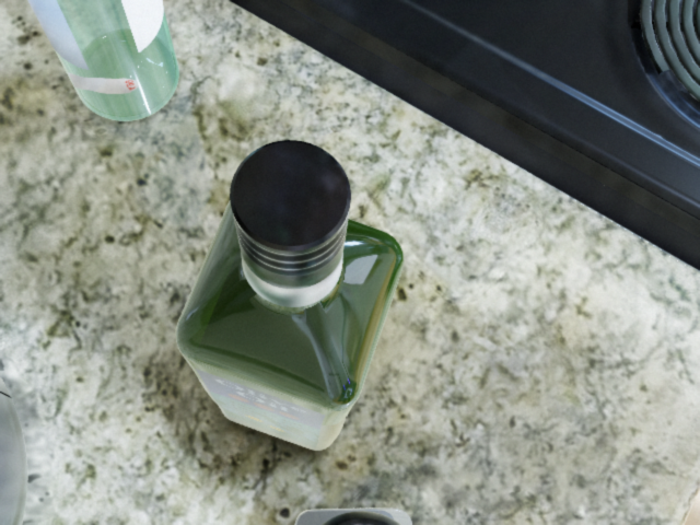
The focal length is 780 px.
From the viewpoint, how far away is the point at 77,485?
466mm

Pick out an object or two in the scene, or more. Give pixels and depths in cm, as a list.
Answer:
- dark green bottle (305, 339): 25.9 cm

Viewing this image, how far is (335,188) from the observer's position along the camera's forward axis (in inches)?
7.89

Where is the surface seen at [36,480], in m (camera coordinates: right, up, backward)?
(-0.188, -0.131, -0.465)

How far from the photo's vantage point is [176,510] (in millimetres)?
465

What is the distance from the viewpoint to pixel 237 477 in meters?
0.473

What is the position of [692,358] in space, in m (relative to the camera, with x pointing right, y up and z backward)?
(0.226, -0.063, -0.513)

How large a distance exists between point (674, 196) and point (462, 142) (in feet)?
0.479

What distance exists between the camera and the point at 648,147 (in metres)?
0.493

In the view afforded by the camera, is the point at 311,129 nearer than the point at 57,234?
No

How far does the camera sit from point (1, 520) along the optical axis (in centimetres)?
39.9

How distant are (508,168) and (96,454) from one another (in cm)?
33.0

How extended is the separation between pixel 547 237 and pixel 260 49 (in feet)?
0.802

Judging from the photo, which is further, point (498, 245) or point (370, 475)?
point (498, 245)

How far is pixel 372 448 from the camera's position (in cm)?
48.3

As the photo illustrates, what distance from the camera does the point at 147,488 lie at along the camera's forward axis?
0.468 metres

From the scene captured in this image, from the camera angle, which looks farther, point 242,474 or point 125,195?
point 125,195

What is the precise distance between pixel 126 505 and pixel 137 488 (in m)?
0.012
